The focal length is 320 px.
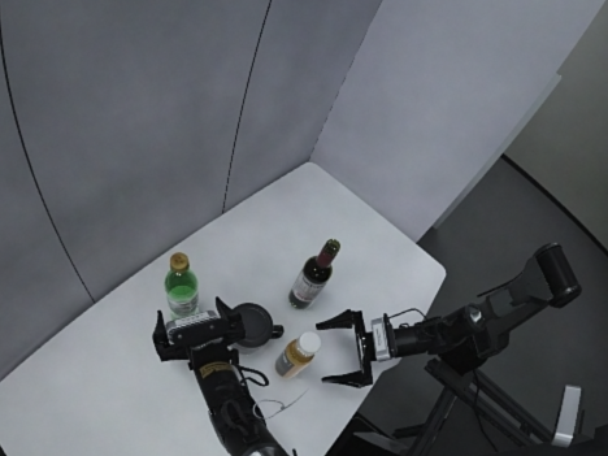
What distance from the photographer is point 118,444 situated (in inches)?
17.77

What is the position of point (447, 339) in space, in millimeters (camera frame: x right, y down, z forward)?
(256, 204, 520)

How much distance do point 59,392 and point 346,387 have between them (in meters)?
0.624

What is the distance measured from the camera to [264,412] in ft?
1.910

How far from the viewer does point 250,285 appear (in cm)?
75.5

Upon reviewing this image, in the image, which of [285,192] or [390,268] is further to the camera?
[285,192]

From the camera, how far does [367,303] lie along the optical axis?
816 mm

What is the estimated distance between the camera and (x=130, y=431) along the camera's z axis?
1.561 feet

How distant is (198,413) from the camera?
1.781 feet

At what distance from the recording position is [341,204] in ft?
3.324

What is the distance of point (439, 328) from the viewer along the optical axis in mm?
528

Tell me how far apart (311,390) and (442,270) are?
22.93 inches

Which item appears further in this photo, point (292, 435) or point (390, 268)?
point (390, 268)

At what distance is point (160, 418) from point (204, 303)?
0.276 m

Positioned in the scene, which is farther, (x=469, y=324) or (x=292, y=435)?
(x=292, y=435)

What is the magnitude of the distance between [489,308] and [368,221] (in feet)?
1.851

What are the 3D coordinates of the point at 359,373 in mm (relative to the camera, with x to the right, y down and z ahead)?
(92, 252, 516)

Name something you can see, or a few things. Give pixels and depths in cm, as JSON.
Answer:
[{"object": "red wine bottle", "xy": [304, 294], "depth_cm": 68.6}, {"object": "orange juice bottle", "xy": [290, 355], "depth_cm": 54.2}, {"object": "green soda bottle", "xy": [182, 290], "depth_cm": 50.2}]
